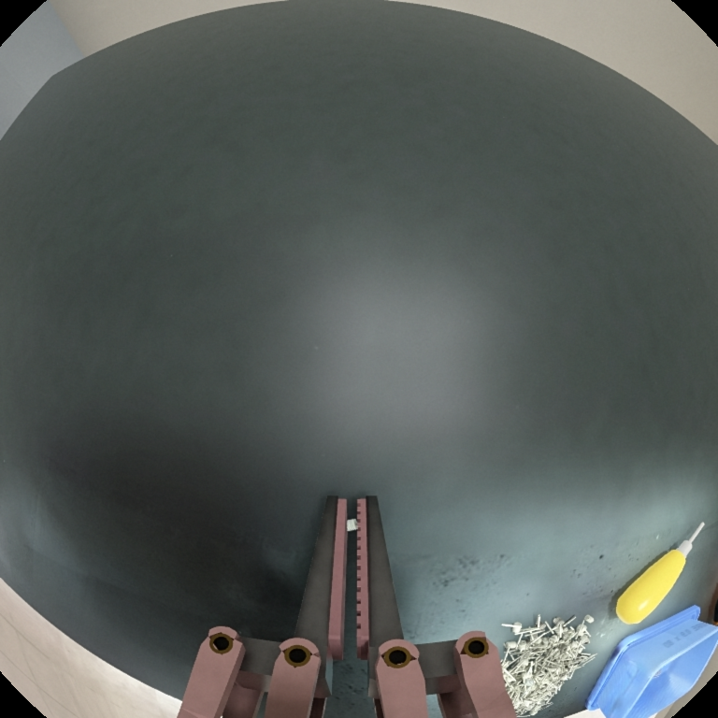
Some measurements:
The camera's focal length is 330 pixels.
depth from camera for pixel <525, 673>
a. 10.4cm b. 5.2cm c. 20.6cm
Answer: a
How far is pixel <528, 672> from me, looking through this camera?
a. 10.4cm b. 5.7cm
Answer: a
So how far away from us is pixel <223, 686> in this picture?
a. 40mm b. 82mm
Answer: a
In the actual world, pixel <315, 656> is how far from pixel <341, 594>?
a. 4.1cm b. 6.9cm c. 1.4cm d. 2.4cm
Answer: d
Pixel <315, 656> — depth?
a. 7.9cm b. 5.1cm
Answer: b
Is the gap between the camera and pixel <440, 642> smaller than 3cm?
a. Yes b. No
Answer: b
